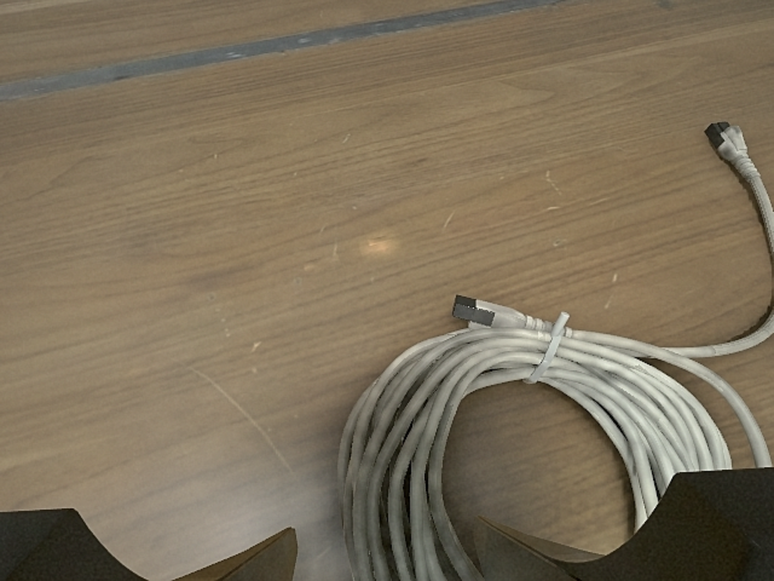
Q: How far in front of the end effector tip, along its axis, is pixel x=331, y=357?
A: around 2.4 inches
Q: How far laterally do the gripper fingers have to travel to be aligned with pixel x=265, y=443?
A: 2.1 inches left
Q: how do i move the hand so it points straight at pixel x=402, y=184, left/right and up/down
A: 0.6 inches right, 4.7 inches up
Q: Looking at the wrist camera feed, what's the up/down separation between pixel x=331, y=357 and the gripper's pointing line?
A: 1.6 inches up
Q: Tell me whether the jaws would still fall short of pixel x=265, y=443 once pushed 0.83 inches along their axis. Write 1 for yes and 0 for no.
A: 1
